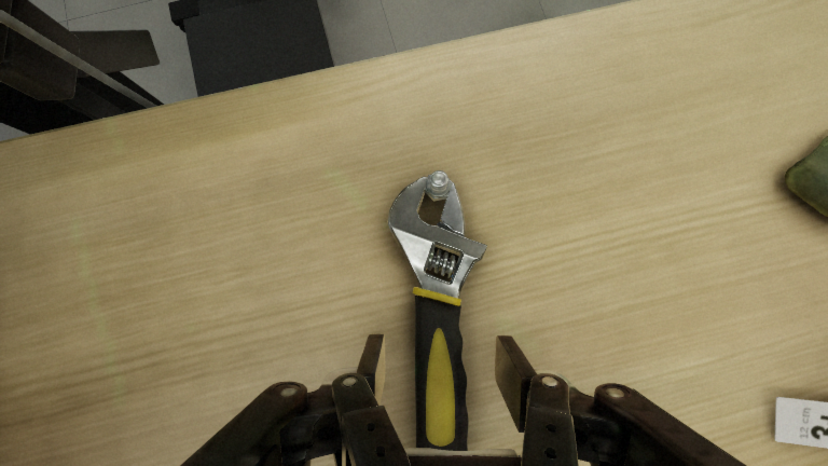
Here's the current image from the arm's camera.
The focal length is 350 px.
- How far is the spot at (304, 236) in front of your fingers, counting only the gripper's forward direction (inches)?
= 1.8
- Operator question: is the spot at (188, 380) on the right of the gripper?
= No
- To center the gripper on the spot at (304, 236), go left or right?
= left
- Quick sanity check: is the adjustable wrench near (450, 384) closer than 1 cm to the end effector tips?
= No
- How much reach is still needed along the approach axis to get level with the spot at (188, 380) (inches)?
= 0.9
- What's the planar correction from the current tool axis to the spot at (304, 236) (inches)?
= left: 3.0, up: 1.9
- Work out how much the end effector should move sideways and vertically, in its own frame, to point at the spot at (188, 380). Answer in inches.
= left: 5.3, down: 1.1
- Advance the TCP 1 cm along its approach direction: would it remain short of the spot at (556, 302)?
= Yes
